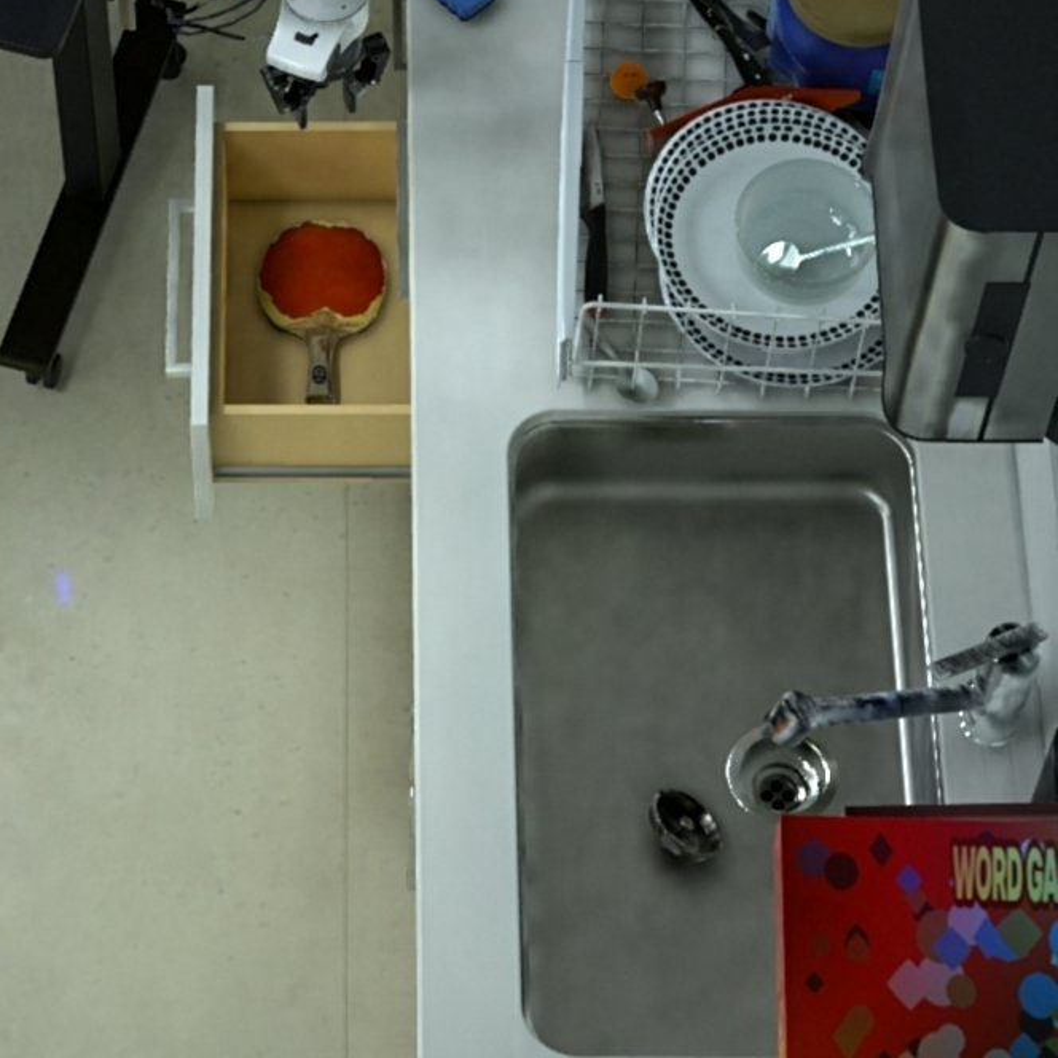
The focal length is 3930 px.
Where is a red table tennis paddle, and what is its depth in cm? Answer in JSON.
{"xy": [313, 295], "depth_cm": 461.0}
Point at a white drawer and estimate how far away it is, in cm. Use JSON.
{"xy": [257, 163], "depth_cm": 462.6}
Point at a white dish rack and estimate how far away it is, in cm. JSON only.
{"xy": [568, 160], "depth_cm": 409.6}
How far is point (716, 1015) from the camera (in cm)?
390.9
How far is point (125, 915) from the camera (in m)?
4.758
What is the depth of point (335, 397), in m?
4.555
